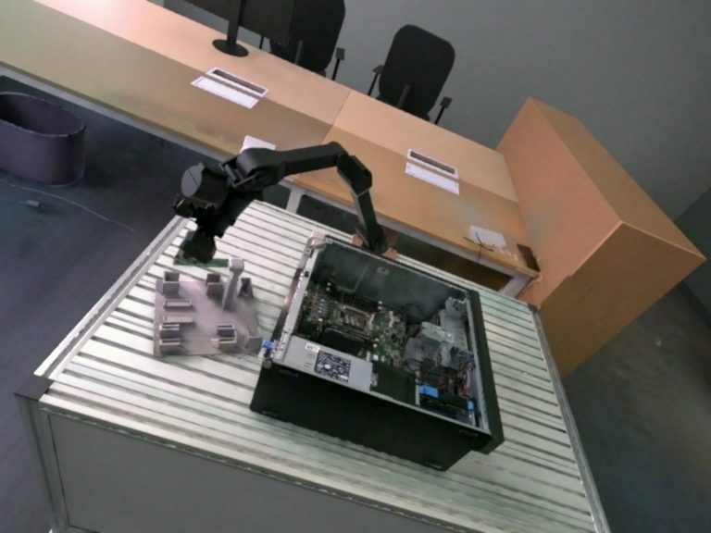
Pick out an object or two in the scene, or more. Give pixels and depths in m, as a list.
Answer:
- grey parts holder [202, 317]: 0.922 m
- waste bin [31, 135]: 1.932 m

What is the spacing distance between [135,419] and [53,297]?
1294 millimetres

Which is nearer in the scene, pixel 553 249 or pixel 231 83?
pixel 553 249

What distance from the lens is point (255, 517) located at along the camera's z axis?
93.7cm

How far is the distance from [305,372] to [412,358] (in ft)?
1.320

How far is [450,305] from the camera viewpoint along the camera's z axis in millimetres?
1057

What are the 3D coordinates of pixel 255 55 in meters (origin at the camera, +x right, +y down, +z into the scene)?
(-0.579, -1.213, 2.393)

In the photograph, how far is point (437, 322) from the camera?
3.557 ft

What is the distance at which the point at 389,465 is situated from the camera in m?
0.836

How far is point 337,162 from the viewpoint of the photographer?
2.854 feet

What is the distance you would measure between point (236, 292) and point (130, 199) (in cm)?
164.7

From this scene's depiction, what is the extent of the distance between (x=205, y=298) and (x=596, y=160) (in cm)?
189.6

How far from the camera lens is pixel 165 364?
0.820 meters

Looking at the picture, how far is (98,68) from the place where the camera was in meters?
1.709

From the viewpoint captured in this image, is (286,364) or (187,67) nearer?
(286,364)

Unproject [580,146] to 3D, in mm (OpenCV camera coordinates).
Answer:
(1126, -599, 2076)

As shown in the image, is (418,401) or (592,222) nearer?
(418,401)

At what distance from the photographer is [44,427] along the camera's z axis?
2.469 ft
